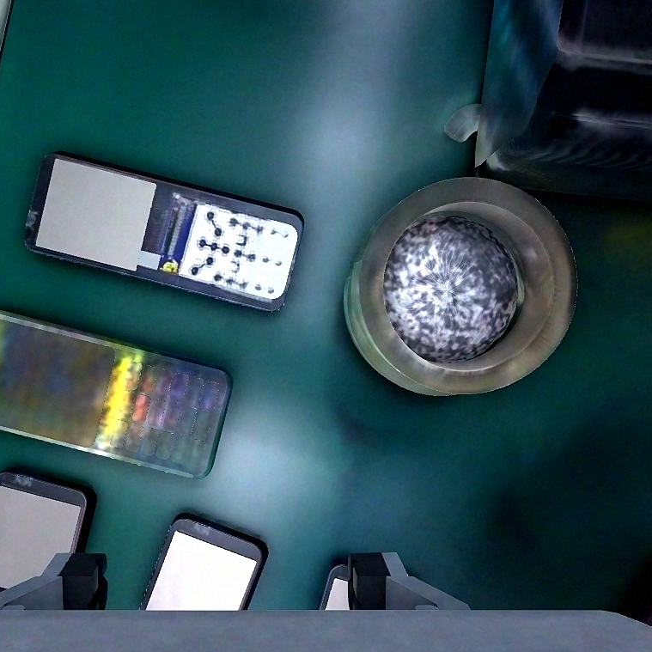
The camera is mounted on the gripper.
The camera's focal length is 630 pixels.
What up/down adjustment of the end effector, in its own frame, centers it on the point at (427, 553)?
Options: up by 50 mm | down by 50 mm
down by 50 mm
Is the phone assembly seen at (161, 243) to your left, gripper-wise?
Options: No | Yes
Yes
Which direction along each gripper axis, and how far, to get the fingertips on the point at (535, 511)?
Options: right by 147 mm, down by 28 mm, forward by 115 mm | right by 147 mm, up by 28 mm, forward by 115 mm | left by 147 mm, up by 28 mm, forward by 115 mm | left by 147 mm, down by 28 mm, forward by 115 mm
right by 147 mm, down by 28 mm, forward by 115 mm
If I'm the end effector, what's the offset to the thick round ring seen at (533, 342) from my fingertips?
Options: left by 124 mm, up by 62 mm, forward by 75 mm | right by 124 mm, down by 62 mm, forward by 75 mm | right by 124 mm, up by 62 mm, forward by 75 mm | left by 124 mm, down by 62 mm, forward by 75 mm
right by 124 mm, up by 62 mm, forward by 75 mm
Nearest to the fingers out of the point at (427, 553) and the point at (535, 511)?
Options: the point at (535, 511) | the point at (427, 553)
the point at (427, 553)
